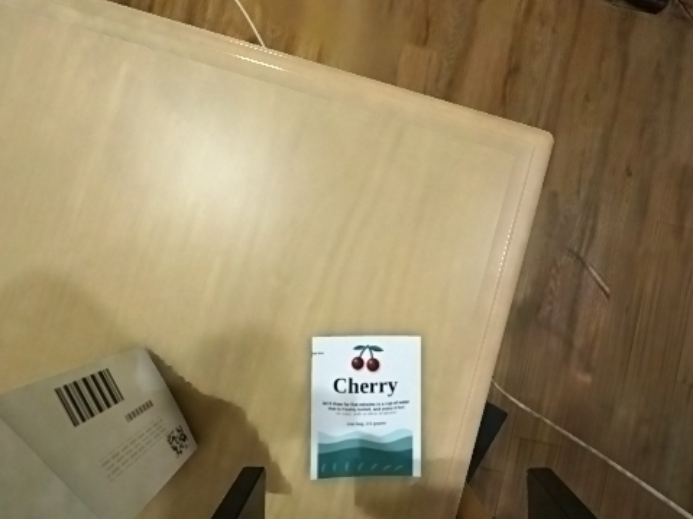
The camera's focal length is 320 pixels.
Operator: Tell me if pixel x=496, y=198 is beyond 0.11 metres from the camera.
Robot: Yes
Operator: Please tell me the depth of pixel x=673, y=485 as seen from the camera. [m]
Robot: 0.888 metres
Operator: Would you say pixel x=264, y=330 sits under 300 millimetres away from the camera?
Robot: Yes
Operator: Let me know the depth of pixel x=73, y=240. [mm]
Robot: 207 millimetres
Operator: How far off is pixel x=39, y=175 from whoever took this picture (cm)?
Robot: 20.9 centimetres
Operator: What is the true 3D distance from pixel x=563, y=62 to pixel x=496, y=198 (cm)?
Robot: 110.3 centimetres
